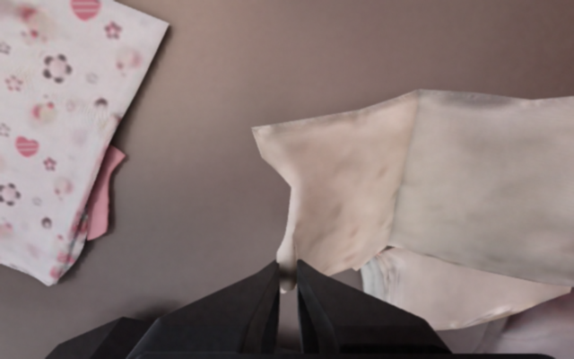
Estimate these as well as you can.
Q1. Give an estimate of the distance between the folded white garment near x=451, y=205 and the point at x=369, y=227. I need it in centimetres. Return JSON.
A1. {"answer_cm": 7.0}

Q2. I want to know how far the folded white garment near x=451, y=205 is from the camera. I need it in centimetres. Return JSON.
A2. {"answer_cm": 16.6}

Q3. What's the range from the camera to the point at x=307, y=224? I need it in centimetres. Return JSON.
A3. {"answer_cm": 11.1}

